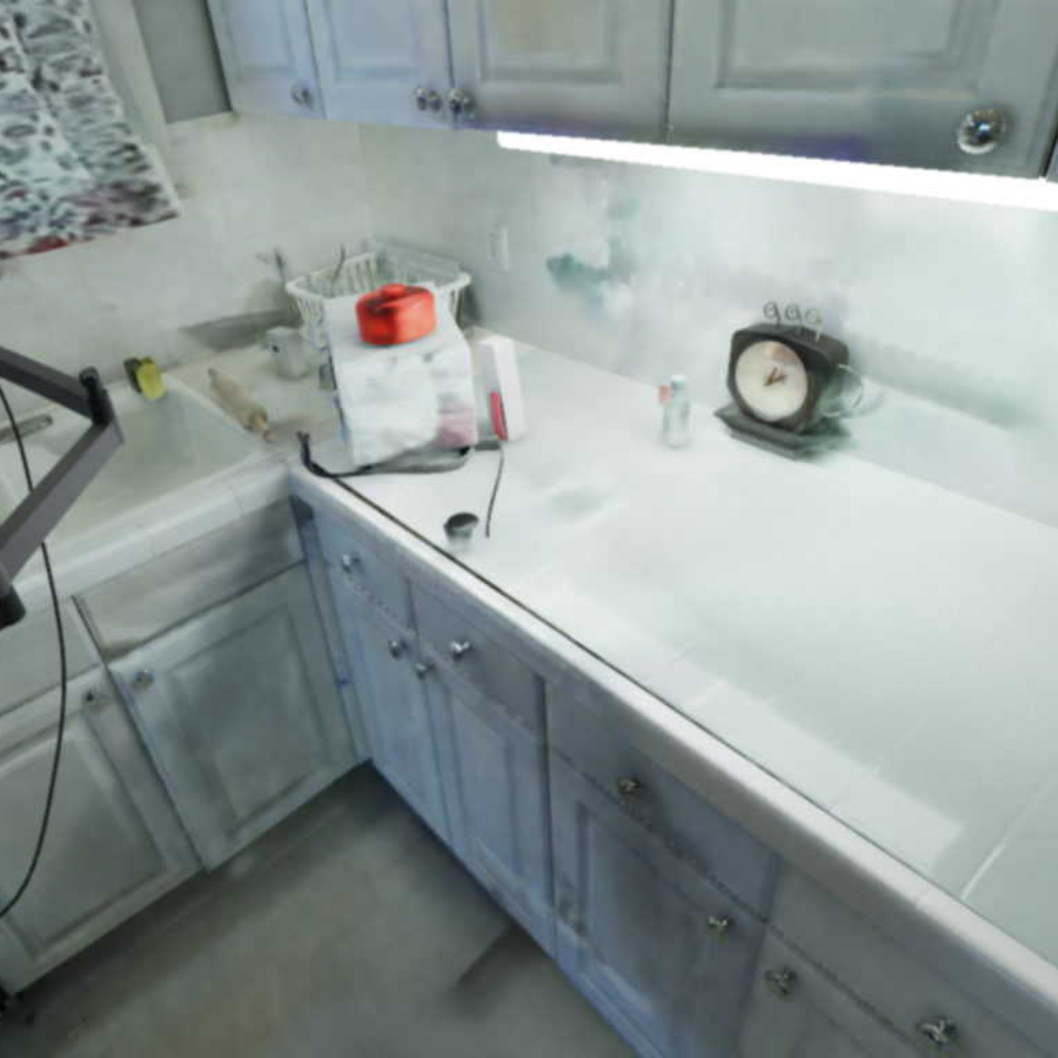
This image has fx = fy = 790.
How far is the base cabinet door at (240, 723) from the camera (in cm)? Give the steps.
Actual size ~ 38.6 cm
Edges: (155, 766), (334, 677)
Size in pixels = sqrt((334 - 155)**2 + (766 - 677)**2) = 200 px
Depth = focal length * actual size / size in pixels = 790 * 38.6 / 200 = 152.5 cm
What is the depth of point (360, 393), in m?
1.242
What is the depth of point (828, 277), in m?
1.132
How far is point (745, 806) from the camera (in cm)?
76.3
